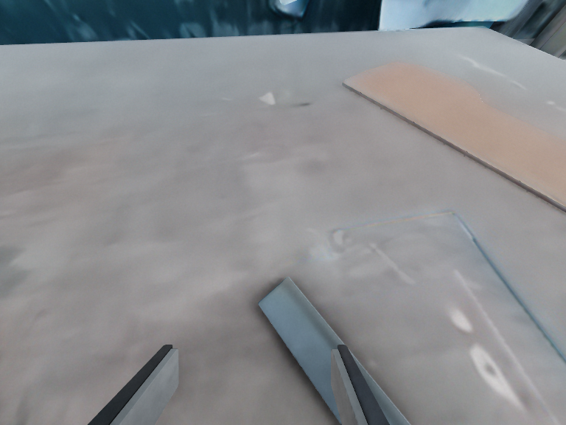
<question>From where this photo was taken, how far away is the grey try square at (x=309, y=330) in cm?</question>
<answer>12.9 centimeters</answer>
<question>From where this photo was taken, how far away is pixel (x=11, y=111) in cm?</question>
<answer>28.6 centimeters</answer>
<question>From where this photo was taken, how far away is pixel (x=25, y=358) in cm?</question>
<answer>12.8 centimeters</answer>
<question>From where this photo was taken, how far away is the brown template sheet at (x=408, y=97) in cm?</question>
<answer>31.6 centimeters</answer>
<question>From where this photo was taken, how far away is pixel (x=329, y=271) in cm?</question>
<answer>16.3 centimeters</answer>
